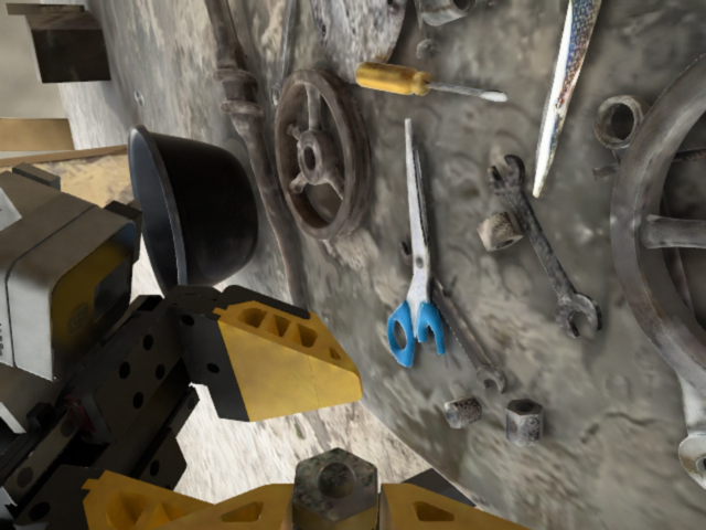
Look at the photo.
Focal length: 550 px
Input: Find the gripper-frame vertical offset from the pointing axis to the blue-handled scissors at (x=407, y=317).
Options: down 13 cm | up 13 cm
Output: down 13 cm
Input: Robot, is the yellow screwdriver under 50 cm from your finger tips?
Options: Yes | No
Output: Yes
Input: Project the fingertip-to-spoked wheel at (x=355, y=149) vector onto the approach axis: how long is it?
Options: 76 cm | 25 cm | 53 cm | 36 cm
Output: 36 cm
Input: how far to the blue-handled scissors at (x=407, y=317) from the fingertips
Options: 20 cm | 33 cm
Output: 33 cm
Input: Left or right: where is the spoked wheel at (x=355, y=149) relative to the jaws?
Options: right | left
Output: right
